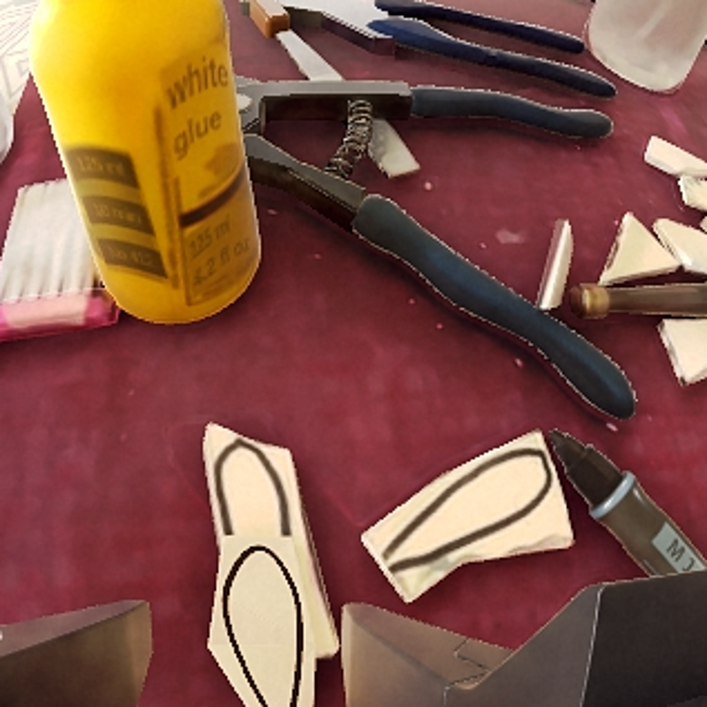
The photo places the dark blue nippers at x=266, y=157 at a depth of 17 centimetres.
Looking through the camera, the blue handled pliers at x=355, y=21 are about 23 centimetres away.
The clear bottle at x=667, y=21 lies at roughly 21 centimetres from the camera.
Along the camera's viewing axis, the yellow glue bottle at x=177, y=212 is 12 centimetres out.
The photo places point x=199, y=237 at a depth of 13 centimetres.
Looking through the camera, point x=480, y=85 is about 23 centimetres away.
